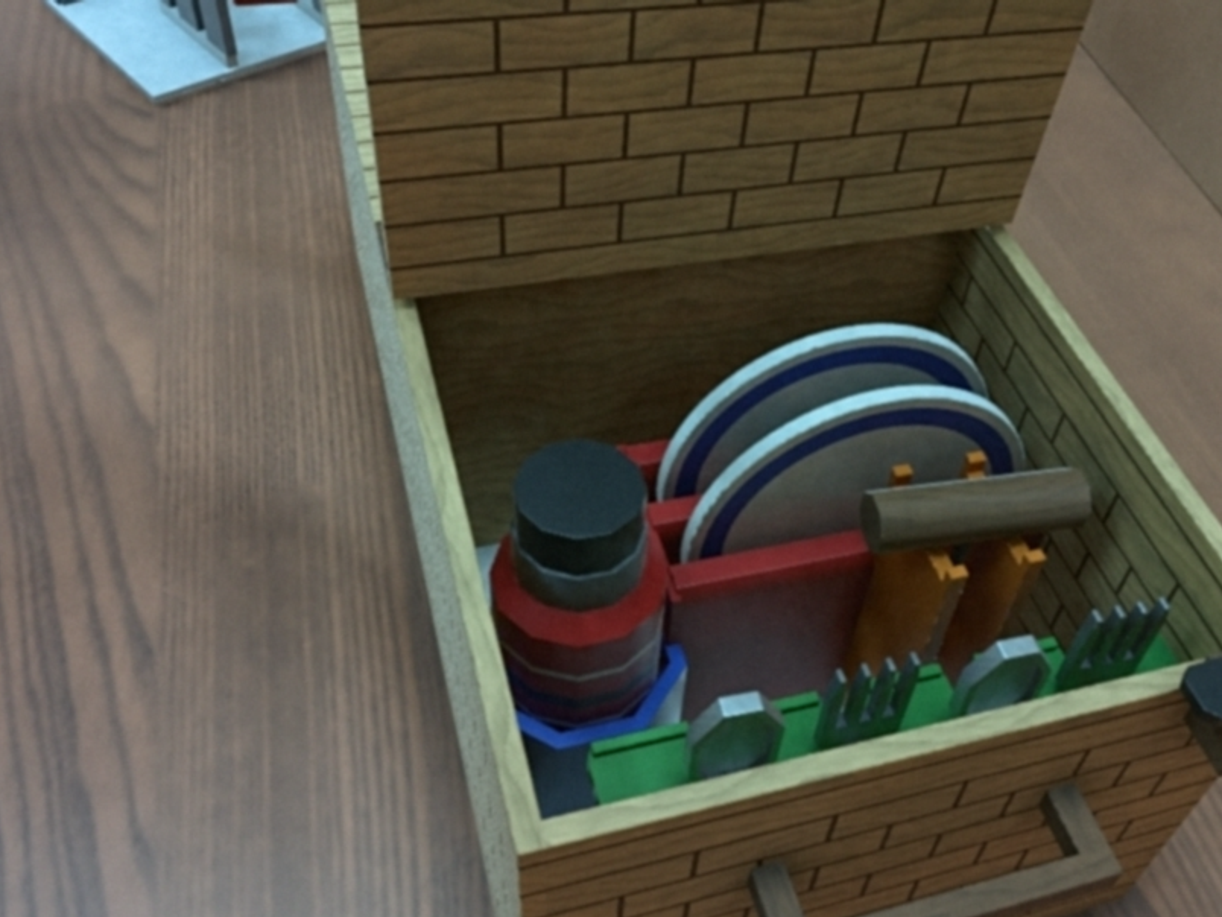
**The cylinder seen at (579,523) width (cm)?**
3.2

**Say the depth of the fork seen at (882,723). (in cm)**
30.7

**I want to know how far the cylinder seen at (579,523) is from the camera. (in cm)**
30.5

